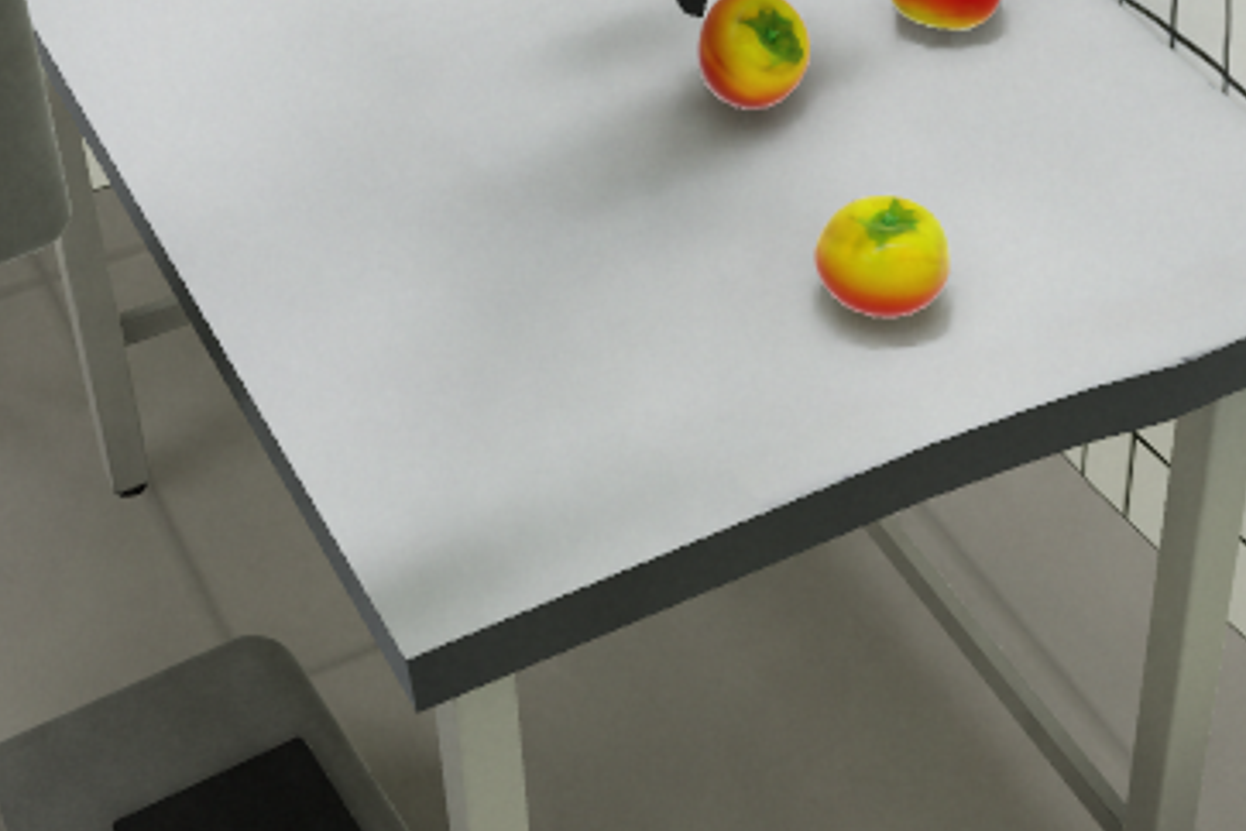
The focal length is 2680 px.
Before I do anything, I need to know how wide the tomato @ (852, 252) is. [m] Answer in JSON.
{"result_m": 0.07}
